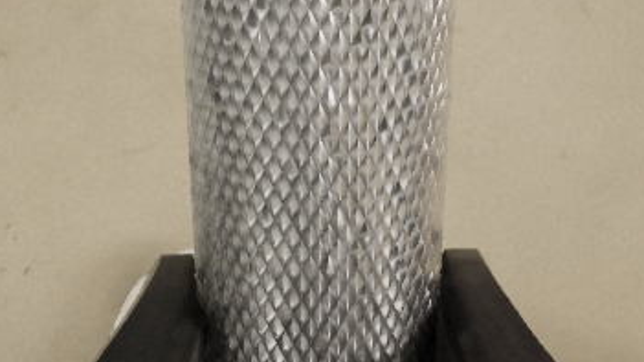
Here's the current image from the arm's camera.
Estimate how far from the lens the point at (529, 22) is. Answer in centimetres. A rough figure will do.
35 centimetres.

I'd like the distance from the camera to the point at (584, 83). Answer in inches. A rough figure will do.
13 inches.

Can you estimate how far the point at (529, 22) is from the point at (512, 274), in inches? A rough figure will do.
3 inches.

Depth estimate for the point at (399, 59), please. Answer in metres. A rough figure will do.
0.09 metres.

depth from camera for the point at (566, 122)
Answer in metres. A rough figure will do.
0.34 metres.

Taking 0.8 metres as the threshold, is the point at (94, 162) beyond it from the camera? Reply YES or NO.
NO.

